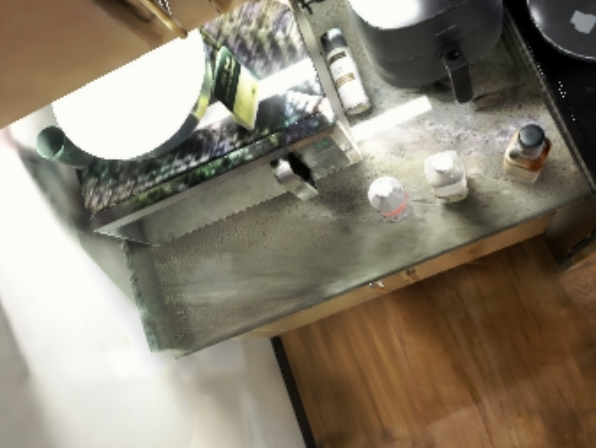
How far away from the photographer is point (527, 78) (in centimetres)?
132.4

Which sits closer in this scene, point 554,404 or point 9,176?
point 9,176

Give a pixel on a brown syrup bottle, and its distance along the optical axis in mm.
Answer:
(524,165), 1183 mm

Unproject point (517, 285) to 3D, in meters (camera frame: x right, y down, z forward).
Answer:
(0.666, 0.189, 2.101)

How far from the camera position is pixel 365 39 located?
122.6 centimetres

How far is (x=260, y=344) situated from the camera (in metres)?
2.056

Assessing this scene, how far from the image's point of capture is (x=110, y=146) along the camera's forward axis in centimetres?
116.7

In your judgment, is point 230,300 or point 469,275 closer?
point 230,300

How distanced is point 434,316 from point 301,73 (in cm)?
121.7

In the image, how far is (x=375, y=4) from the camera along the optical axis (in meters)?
1.115

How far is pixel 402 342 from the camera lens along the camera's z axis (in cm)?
216.3

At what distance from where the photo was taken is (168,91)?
1201 mm

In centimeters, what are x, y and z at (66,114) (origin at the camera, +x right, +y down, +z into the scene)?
(-39.2, -18.5, 113.4)

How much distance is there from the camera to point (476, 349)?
210.4cm

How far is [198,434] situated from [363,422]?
2.890ft

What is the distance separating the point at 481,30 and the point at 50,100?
0.754 metres

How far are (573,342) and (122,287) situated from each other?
1.376 m

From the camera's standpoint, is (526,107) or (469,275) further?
(469,275)
